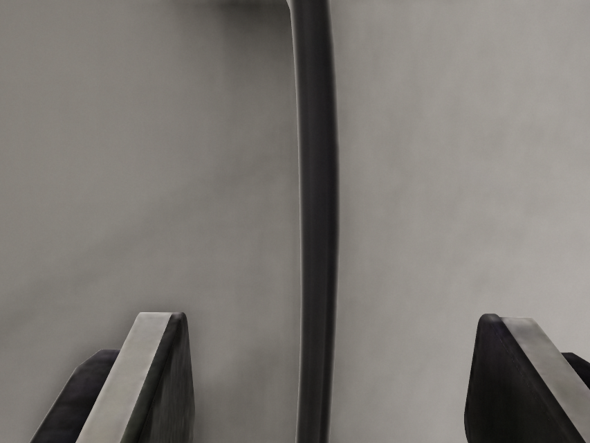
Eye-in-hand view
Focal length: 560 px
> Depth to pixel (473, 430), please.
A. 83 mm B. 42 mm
A. 83 mm
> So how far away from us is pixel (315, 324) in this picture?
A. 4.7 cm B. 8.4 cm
B. 8.4 cm
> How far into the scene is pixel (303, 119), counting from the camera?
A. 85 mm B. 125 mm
A. 85 mm
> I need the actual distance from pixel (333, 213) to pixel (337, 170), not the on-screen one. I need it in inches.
0.3 in
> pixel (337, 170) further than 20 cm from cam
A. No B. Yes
A. No
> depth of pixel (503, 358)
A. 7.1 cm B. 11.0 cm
A. 7.1 cm
